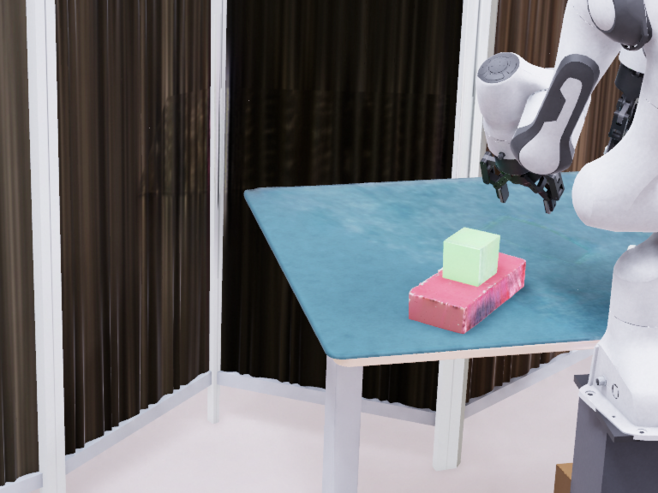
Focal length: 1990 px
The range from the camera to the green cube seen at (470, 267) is 3.3 m.
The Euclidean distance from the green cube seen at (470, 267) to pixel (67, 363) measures 1.0 m.
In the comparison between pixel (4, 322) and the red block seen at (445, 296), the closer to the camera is the red block seen at (445, 296).
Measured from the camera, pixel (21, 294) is 3.8 m away.
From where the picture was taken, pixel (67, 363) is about 4.0 m away.
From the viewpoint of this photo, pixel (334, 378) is 3.6 m away.
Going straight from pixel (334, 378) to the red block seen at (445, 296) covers 0.4 m.
